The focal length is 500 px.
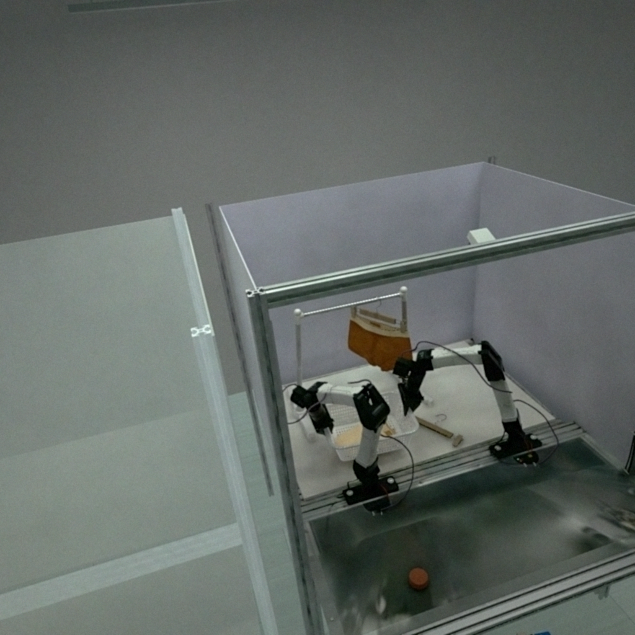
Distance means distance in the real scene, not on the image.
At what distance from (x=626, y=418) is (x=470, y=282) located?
3.267 feet

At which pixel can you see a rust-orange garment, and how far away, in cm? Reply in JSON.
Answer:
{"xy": [368, 332], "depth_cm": 224.6}

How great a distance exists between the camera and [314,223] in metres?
2.204

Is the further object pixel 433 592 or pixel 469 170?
pixel 469 170

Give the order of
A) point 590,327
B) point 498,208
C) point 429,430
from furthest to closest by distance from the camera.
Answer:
1. point 498,208
2. point 429,430
3. point 590,327

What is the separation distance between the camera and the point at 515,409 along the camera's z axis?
188.9 cm

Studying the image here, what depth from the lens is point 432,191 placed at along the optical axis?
2.301 m

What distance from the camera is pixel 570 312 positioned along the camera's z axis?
1.969 m

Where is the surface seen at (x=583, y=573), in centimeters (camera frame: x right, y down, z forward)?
(80.0, 77.0, 152.0)

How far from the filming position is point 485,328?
259.4 cm

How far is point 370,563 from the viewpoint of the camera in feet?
5.242

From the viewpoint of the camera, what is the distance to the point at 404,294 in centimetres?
216.8

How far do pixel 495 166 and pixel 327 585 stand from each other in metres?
1.801

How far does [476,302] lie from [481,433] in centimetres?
79.7

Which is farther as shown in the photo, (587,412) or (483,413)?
(483,413)

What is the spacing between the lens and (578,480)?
5.943 ft

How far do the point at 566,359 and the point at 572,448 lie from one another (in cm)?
35.1

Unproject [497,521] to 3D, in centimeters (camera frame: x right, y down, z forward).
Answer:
(60.4, 68.3, 169.3)
